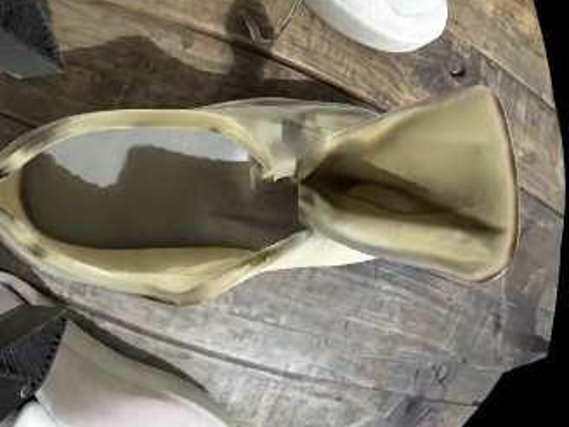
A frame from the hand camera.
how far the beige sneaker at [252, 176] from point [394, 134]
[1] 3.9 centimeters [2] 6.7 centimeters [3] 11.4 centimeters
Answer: [3]
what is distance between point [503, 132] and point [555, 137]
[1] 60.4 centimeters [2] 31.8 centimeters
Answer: [2]
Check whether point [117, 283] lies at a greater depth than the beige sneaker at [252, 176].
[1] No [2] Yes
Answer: [1]
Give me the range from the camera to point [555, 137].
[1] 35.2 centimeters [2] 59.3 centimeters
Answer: [1]
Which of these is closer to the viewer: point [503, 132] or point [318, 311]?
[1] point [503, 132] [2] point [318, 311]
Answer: [1]
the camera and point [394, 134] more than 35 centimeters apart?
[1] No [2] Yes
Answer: [1]
